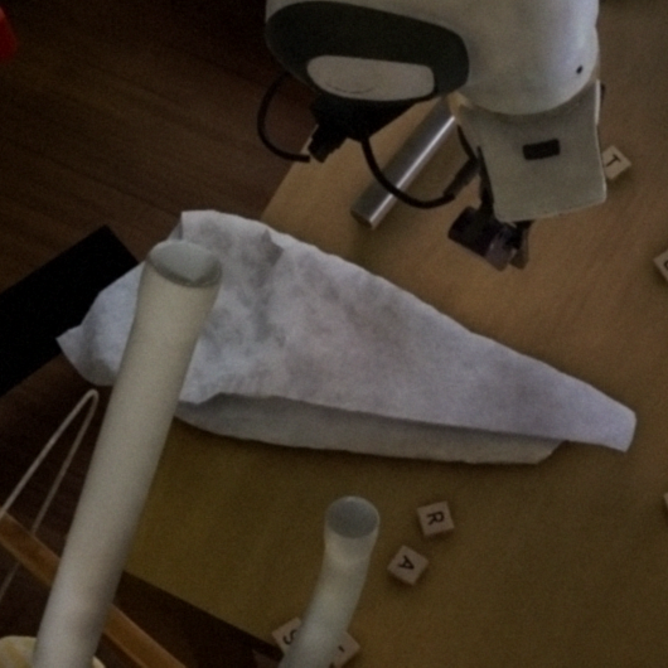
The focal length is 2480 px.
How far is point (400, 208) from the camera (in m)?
1.653
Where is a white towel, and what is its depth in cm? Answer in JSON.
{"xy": [386, 349], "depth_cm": 157.0}
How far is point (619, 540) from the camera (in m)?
1.542
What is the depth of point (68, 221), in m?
2.503
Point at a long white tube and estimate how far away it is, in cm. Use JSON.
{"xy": [132, 459], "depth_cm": 59.1}
